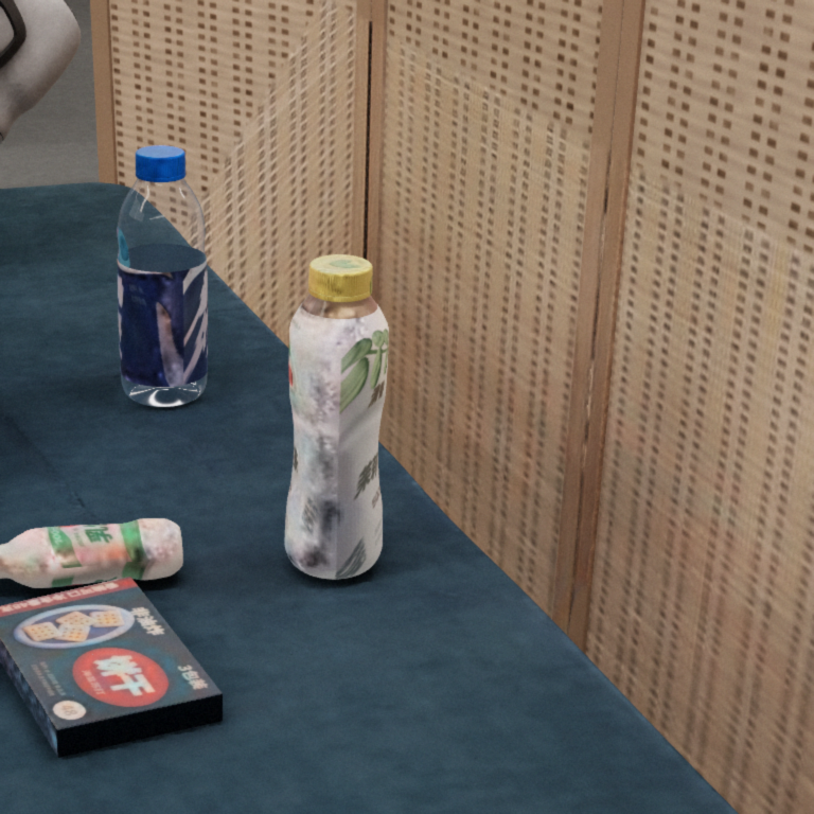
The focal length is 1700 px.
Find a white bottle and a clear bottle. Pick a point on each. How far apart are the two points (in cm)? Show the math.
White bottle: at (332, 492), depth ≈ 108.3 cm
Clear bottle: at (161, 336), depth ≈ 132.6 cm
Difference across the image ≈ 18.1 cm
Depth difference = 132.6 - 108.3 = 24.3 cm
Total distance = sqrt(difference across the image^2 + depth difference^2) = sqrt(18.1^2 + 24.3^2) = 30.3 cm
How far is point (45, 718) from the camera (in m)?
0.935
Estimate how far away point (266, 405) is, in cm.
137.2
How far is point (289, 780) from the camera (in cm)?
91.5
